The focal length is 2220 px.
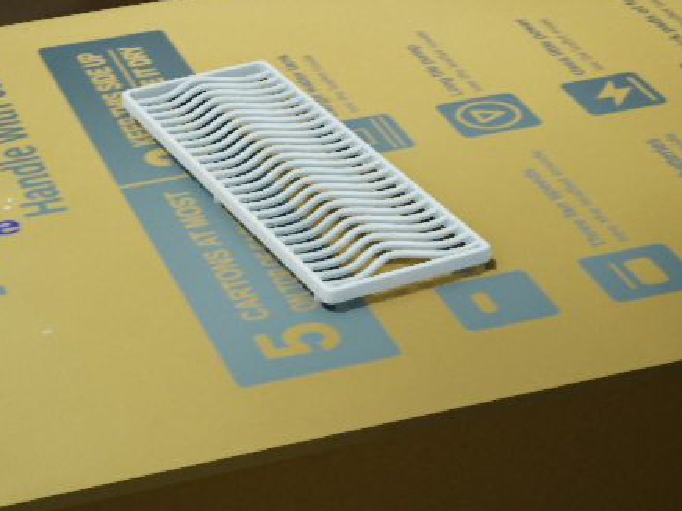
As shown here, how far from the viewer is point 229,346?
974 mm

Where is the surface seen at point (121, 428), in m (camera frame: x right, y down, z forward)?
(-0.091, 0.072, 0.918)

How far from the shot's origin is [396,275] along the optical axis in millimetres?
1006

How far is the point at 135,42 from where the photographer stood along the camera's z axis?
1.269 meters

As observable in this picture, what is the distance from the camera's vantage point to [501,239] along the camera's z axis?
105.4 centimetres

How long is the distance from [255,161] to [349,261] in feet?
0.326

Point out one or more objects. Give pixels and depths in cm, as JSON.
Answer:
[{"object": "white wavy grid insert", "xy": [246, 105], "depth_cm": 116.8}]

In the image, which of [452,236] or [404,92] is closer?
[452,236]

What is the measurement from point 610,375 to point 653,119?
10.04 inches

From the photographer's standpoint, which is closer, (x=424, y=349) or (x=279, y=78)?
(x=424, y=349)

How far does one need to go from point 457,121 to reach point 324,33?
0.139 metres

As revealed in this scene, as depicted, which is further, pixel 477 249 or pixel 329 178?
pixel 329 178

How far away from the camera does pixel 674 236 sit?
1.054 meters

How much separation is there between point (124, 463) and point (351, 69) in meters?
0.394

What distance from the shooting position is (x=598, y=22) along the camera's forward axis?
4.200 feet

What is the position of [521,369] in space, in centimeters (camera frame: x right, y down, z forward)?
(7.7, 4.9, 95.3)

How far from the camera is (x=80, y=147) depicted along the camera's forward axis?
3.775 feet

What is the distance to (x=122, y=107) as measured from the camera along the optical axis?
46.98 inches
